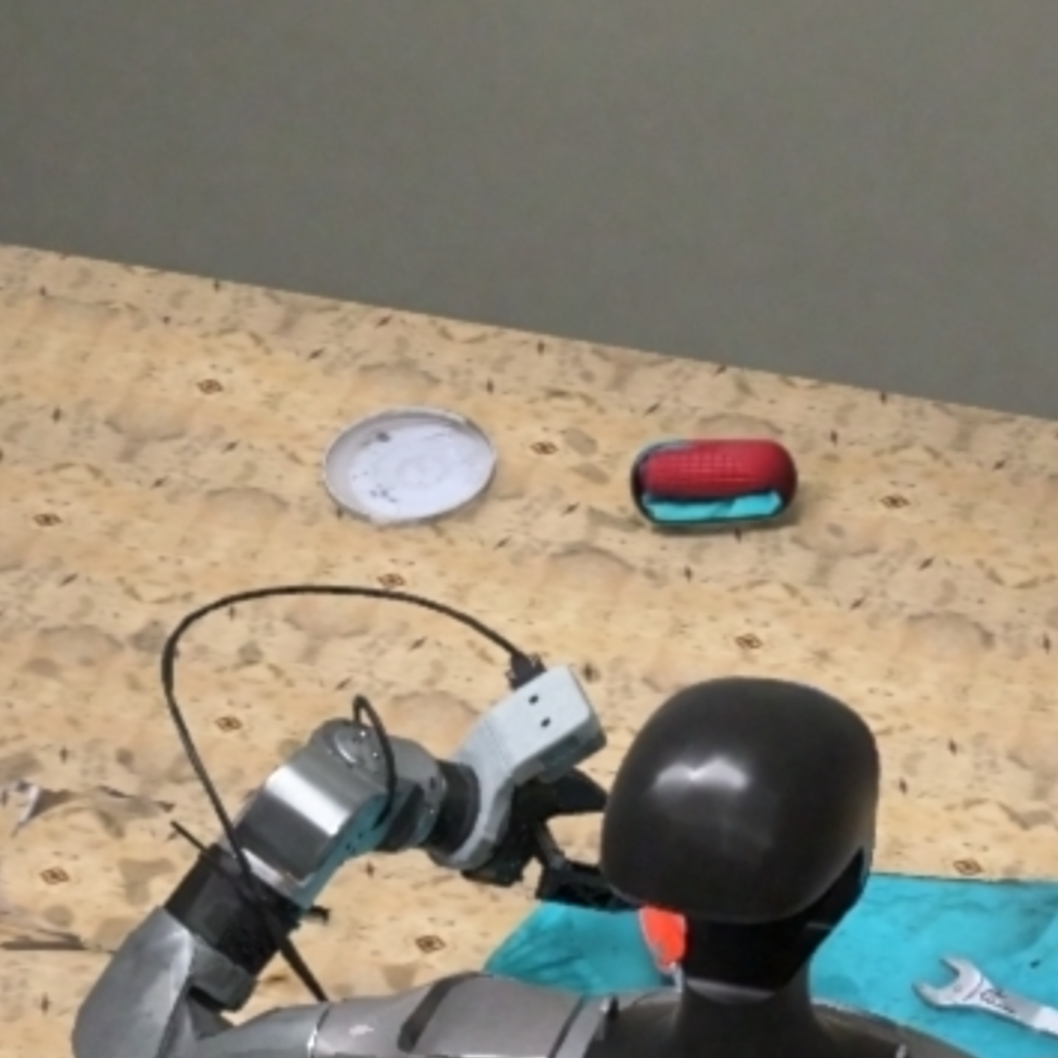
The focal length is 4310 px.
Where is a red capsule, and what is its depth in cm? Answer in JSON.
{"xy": [673, 476], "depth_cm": 264.5}
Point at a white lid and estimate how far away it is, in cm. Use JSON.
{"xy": [384, 479], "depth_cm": 271.3}
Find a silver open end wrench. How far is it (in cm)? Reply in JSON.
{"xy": [1011, 1005], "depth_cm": 240.2}
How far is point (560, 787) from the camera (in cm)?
232.4
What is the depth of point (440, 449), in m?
2.731
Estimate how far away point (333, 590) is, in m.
2.273
